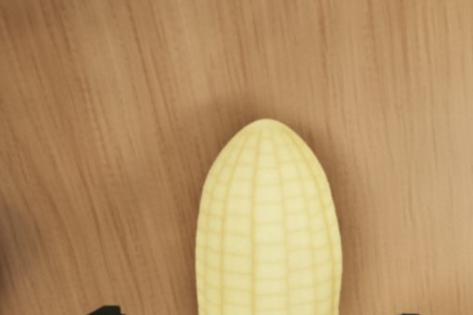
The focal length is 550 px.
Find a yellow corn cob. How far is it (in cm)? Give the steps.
Location: (240, 238)
Edges: (196, 277), (341, 277)
Apparent span = 341 - 196 = 145 px
Actual span ≈ 3.0 cm
Depth = focal length · actual span / apparent span = 550 · 3.0 / 145 = 11.4 cm
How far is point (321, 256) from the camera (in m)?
0.11
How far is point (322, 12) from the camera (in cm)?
12.4
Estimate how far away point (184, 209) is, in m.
0.14
